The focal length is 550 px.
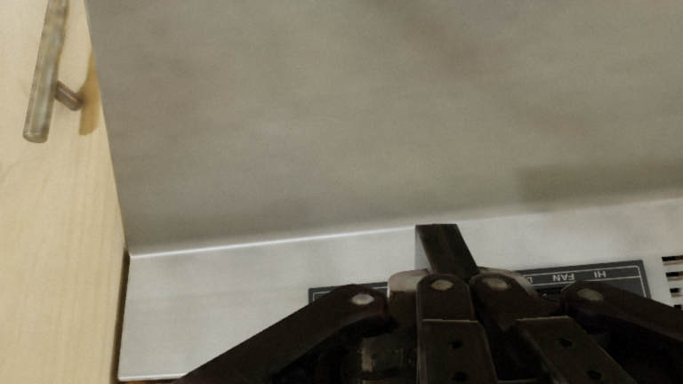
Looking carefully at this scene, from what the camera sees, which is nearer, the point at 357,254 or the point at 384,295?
the point at 384,295

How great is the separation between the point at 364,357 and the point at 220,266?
0.17 meters

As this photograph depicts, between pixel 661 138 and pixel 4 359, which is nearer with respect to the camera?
pixel 661 138

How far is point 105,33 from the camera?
196 mm

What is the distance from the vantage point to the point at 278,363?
97 mm

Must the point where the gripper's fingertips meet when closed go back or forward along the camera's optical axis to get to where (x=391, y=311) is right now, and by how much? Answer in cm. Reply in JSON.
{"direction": "back", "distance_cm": 4.7}

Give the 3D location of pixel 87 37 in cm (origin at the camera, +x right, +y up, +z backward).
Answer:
(-16.4, 9.9, -35.8)

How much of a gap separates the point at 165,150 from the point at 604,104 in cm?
17.5

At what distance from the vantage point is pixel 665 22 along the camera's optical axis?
0.592 ft

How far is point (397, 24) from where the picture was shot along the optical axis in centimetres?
18.7

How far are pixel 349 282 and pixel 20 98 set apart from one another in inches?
9.87

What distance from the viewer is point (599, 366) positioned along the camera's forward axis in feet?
0.29

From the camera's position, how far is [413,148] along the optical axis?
0.23 metres

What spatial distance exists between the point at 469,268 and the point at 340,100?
0.10 m

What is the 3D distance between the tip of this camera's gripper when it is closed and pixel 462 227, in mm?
87

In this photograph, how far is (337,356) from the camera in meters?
0.13

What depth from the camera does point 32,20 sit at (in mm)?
376

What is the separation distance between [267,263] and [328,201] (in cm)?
4.7

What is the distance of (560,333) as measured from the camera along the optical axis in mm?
98

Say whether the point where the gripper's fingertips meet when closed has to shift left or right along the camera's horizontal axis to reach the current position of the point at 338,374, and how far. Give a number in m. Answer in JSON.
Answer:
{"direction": "left", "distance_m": 0.029}

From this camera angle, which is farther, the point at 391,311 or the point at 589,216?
the point at 589,216

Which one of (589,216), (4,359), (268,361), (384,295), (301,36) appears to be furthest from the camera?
(4,359)

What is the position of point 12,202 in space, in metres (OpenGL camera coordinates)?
(-0.193, -0.006, -0.325)

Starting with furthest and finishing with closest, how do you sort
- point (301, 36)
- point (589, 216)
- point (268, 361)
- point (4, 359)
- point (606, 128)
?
point (4, 359) > point (589, 216) > point (606, 128) > point (301, 36) > point (268, 361)

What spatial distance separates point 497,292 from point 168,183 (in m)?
0.17

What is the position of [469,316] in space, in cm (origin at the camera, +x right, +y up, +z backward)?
(2.5, -2.5, -11.1)

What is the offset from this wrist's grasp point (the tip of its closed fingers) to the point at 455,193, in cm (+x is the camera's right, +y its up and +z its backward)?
(2.1, 1.9, -7.2)
